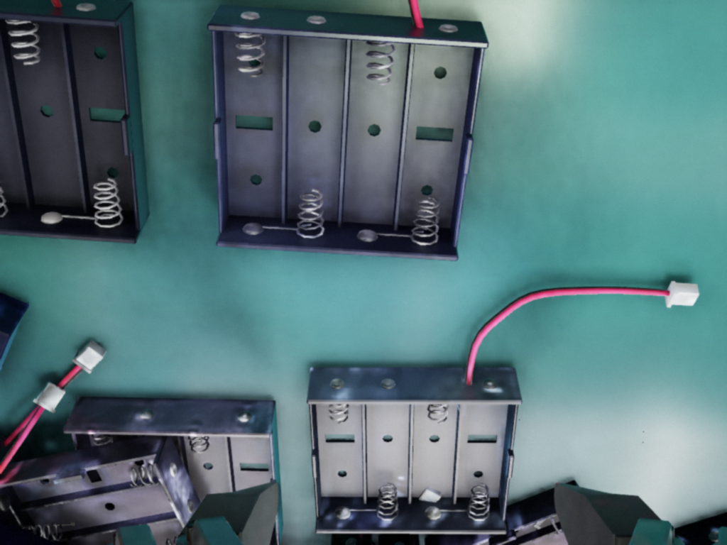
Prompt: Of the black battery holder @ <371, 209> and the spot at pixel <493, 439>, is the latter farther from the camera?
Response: Yep

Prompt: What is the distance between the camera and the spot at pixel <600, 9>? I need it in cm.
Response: 19.8 cm

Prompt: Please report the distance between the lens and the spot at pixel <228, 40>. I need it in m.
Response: 0.202 m

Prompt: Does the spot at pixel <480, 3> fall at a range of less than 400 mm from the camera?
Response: Yep

